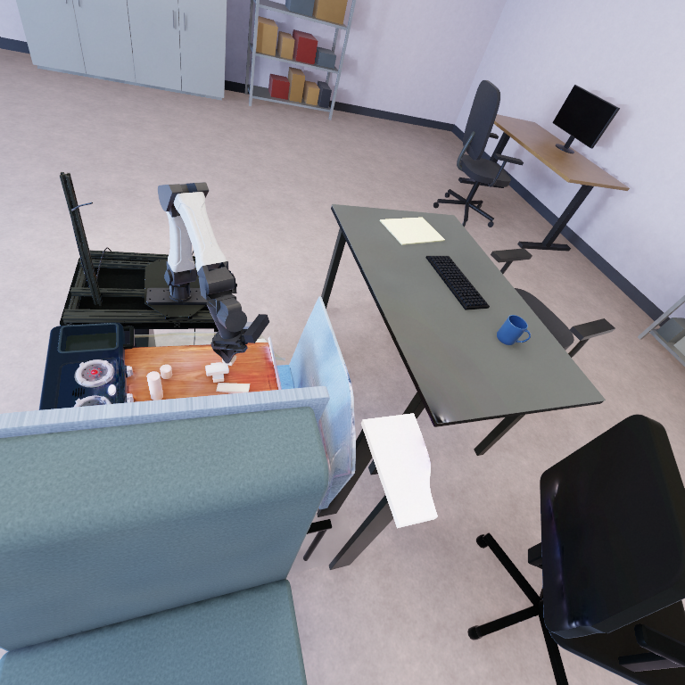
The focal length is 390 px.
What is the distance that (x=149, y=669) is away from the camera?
89.8cm

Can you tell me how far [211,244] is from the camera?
94.9 cm

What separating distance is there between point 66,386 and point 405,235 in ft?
4.982

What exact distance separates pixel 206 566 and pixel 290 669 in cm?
37.1

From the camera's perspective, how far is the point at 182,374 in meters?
1.131

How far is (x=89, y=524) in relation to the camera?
58.9 centimetres

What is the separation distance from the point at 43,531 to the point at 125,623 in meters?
0.560

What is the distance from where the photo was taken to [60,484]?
1.957ft

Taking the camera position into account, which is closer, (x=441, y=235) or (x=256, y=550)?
(x=256, y=550)

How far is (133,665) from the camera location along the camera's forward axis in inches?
35.24

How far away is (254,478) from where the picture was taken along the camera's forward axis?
2.229ft

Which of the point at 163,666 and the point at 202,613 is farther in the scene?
the point at 202,613

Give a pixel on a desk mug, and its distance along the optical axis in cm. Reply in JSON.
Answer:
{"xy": [514, 333], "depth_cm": 149.9}

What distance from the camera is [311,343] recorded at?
137.6cm

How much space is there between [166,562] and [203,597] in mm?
335

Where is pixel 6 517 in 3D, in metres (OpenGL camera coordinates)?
(-0.475, -0.248, -0.555)

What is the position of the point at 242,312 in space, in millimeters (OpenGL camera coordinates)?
(-242, 72, -945)

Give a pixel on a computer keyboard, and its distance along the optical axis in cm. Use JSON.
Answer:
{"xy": [449, 269], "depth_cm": 179.1}

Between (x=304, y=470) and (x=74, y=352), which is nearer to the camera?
(x=304, y=470)
